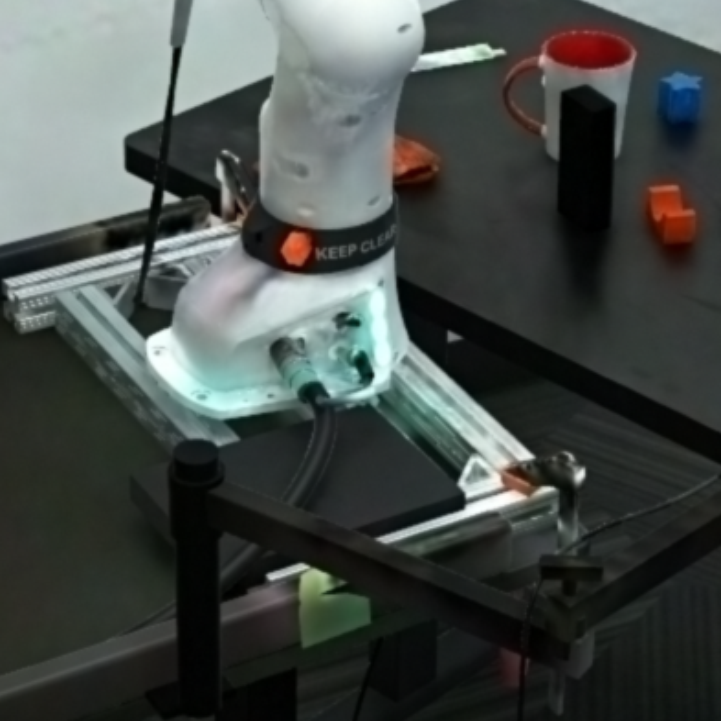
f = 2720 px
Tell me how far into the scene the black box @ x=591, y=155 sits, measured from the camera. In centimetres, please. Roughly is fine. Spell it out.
Two hundred fifty centimetres
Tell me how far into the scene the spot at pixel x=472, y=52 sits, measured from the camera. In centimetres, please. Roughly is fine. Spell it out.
Two hundred eighty-seven centimetres
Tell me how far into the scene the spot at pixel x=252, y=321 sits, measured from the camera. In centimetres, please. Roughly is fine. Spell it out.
Two hundred twenty-two centimetres
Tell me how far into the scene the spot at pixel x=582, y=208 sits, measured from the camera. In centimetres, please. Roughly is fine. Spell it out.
Two hundred fifty-four centimetres
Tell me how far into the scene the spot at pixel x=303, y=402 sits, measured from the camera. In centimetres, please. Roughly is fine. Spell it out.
Two hundred nineteen centimetres
